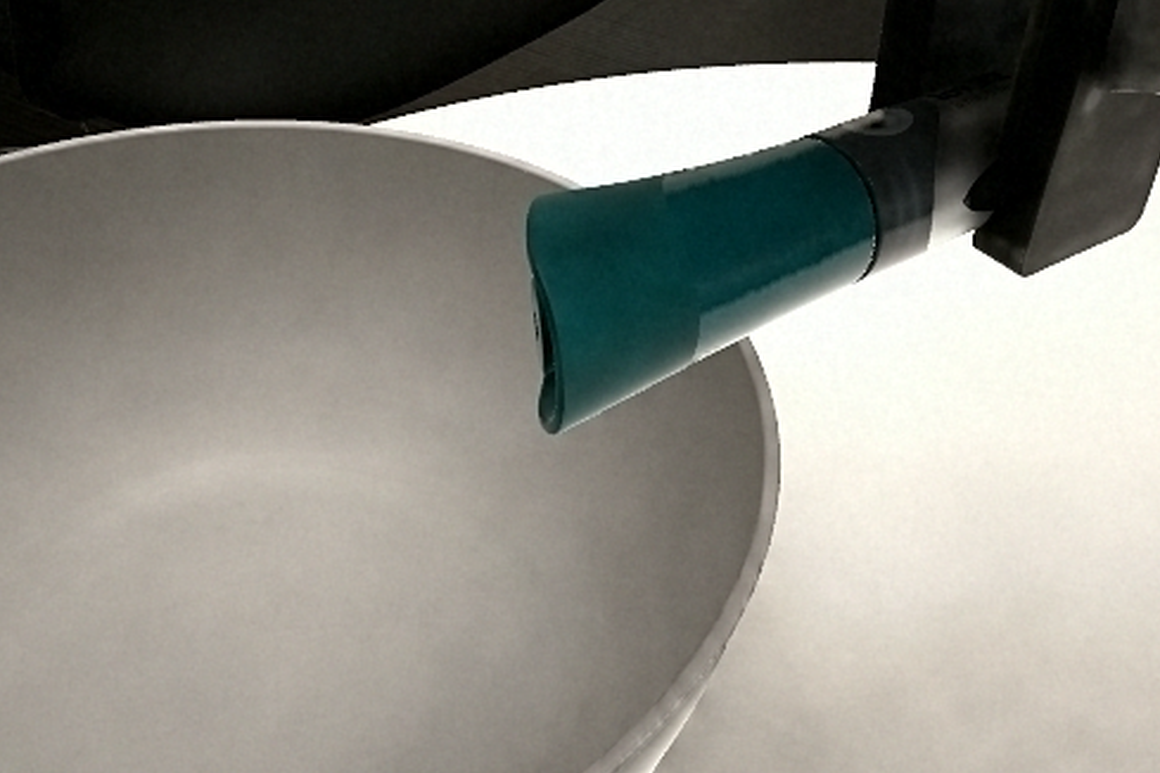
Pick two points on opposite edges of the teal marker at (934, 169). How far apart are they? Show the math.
Physical size ≈ 1.6 cm
Opposite edges: (909, 99), (958, 236)
Apparent size = √((958 − 909)² + (236 − 99)²) = 145 px
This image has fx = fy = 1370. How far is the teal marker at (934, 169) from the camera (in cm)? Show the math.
Depth = focal length × physical size ÷ apparent size = 1370 × 1.6 ÷ 145 = 15.1 cm
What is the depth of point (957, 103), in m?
0.15
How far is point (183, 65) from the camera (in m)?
0.92
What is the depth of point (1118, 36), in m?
0.13
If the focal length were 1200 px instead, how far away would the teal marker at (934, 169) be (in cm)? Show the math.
Depth = focal length × physical size ÷ apparent size = 1200 × 1.6 ÷ 145 = 13.2 cm
